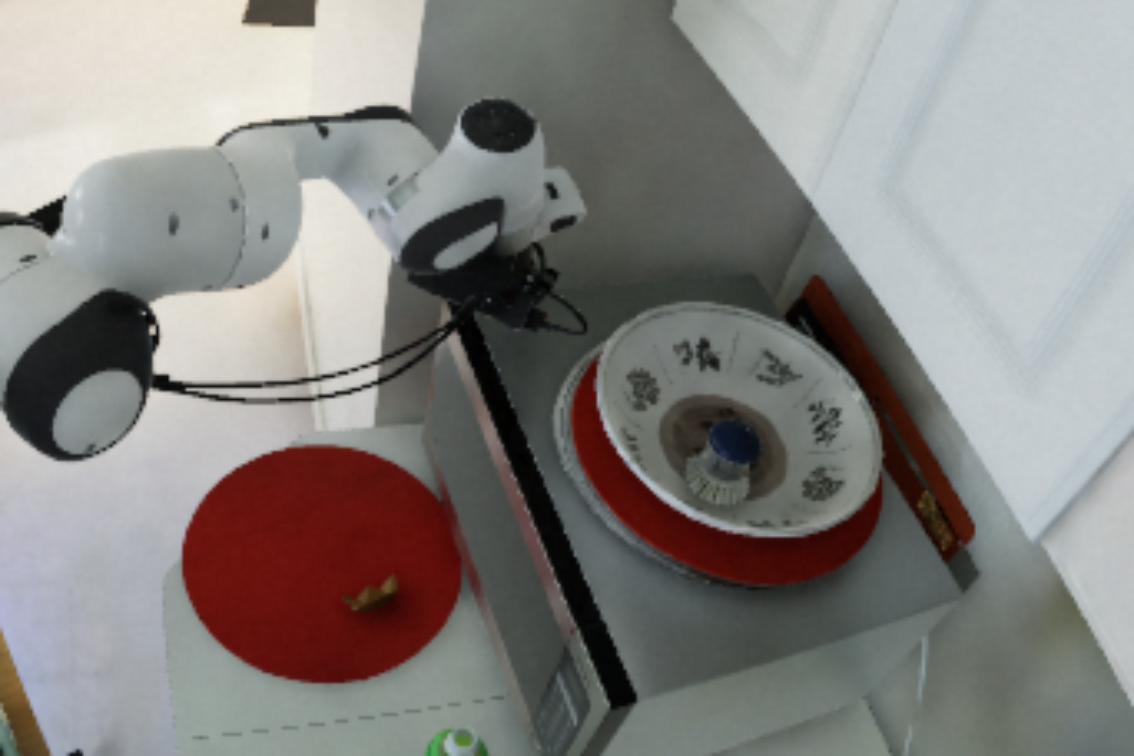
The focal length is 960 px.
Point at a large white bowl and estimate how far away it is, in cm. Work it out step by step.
Pixel: (704, 356)
Edges: (603, 354), (875, 489)
Span in pixels = sqrt((875 - 603)^2 + (489 - 354)^2) = 304 px
Real span: about 32.9 cm
Distance from the camera = focal length * real span / span in pixels = 960 * 32.9 / 304 = 103.9 cm
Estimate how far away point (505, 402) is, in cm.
106.4
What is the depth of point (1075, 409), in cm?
51.3
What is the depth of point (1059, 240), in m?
0.514
